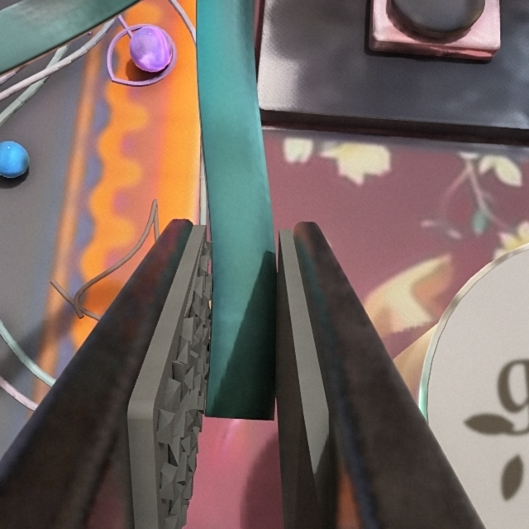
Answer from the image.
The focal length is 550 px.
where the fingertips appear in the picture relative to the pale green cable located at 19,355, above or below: Above
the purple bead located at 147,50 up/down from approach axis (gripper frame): Up: 40 millimetres
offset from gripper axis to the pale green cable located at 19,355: Left: 101 millimetres, down: 85 millimetres
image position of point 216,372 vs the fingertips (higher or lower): Lower
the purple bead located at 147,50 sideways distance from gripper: Left: 49 millimetres
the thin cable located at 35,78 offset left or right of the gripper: Left: 104 millimetres
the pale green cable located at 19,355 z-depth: 238 millimetres
